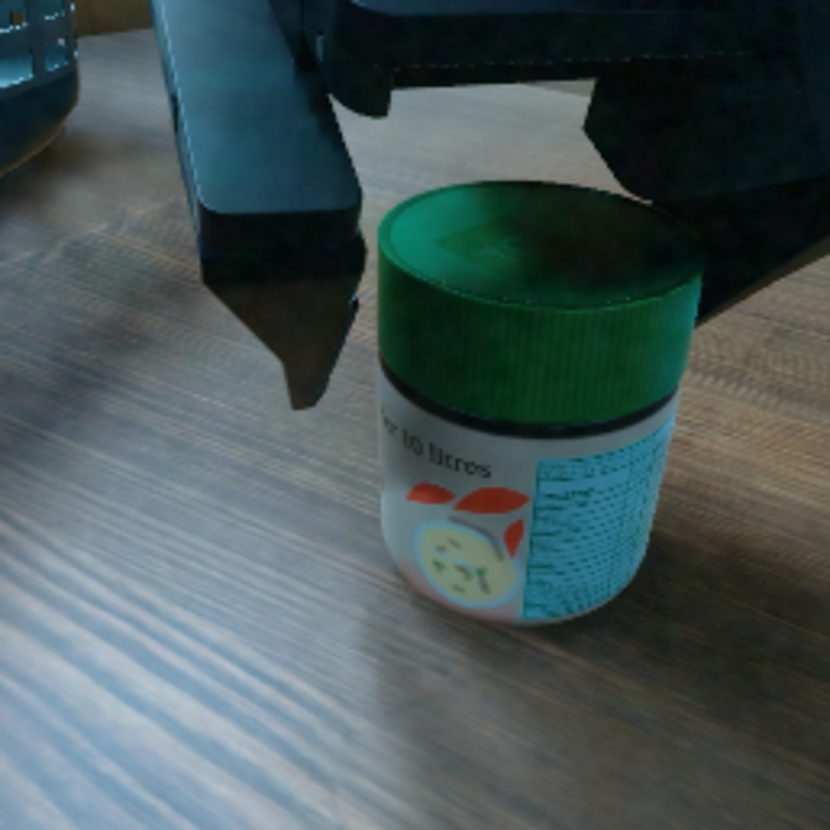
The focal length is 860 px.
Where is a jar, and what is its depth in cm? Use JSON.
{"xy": [469, 489], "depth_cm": 17.0}
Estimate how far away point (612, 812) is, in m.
0.157
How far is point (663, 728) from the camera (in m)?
0.173
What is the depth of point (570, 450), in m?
0.163
